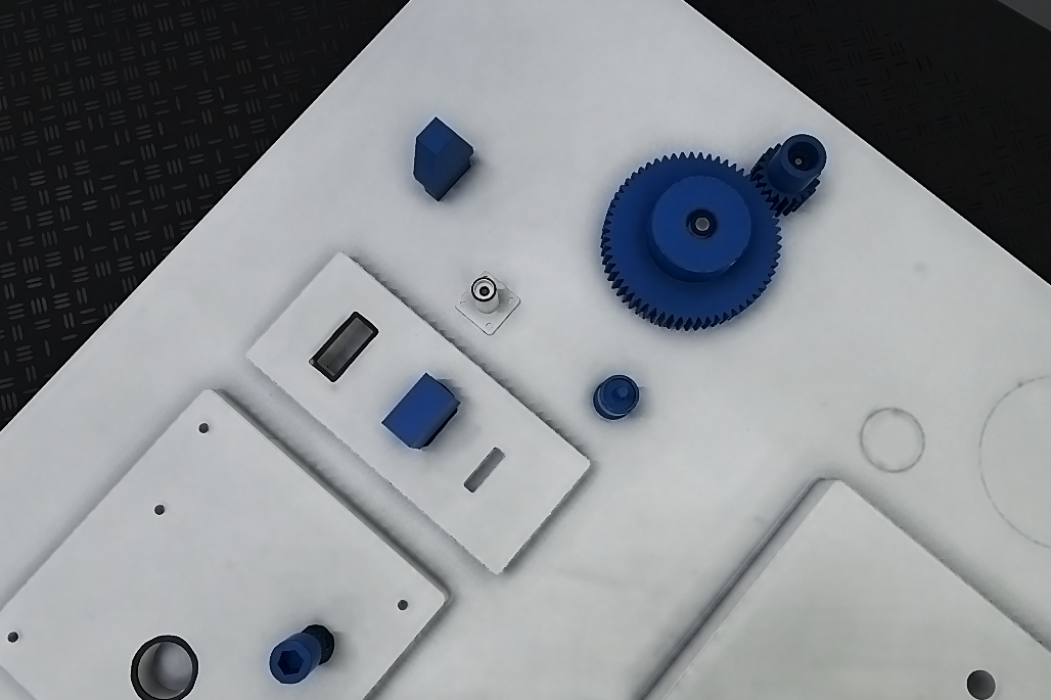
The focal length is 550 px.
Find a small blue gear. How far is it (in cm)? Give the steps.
Pixel: (784, 186)
Opposite edges: (767, 149), (812, 194)
Size in pixels = √((812 - 767)² + (194 - 149)²) = 64 px
Actual size ≈ 2.2 cm
Distance = focal length · actual size / size in pixels = 550 · 2.2 / 64 = 18.9 cm
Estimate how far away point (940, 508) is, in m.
0.194
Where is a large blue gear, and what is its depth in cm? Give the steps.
Pixel: (667, 287)
Opposite edges: (605, 216), (775, 267)
Size in pixels = √((775 - 605)² + (267 - 216)²) = 177 px
Actual size ≈ 6.2 cm
Distance = focal length · actual size / size in pixels = 550 · 6.2 / 177 = 19.3 cm
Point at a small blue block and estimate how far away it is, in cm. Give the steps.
Pixel: (432, 168)
Opposite edges: (417, 180), (459, 134)
Size in pixels = √((459 - 417)² + (180 - 134)²) = 62 px
Actual size ≈ 2.2 cm
Distance = focal length · actual size / size in pixels = 550 · 2.2 / 62 = 19.5 cm
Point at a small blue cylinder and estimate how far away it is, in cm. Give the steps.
Pixel: (298, 657)
Opposite edges: (275, 677), (321, 631)
Size in pixels = √((321 - 275)² + (677 - 631)²) = 65 px
Actual size ≈ 2.0 cm
Distance = focal length · actual size / size in pixels = 550 · 2.0 / 65 = 16.9 cm
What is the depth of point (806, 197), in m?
0.193
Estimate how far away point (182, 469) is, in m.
0.185
